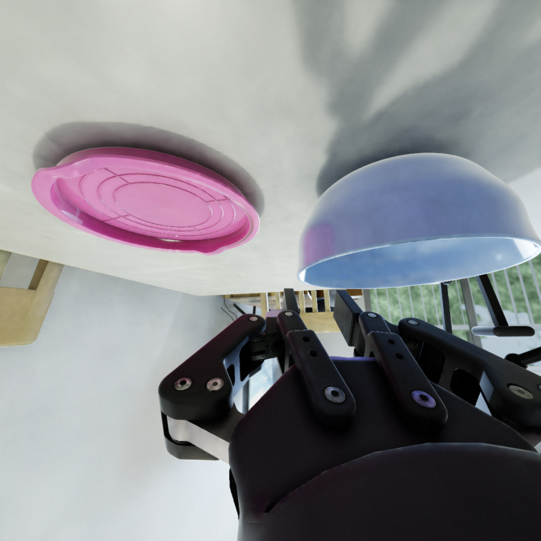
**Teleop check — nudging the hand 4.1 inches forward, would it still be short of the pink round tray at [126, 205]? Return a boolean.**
False

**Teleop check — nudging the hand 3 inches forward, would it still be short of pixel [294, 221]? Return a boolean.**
True

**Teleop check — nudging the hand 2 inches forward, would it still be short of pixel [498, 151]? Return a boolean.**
False

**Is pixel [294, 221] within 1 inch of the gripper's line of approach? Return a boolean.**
False

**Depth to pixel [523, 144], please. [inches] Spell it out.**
Six inches

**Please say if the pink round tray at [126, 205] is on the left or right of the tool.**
Left

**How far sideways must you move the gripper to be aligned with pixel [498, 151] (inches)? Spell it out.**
Right: five inches

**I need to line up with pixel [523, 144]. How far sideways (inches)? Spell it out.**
Right: five inches

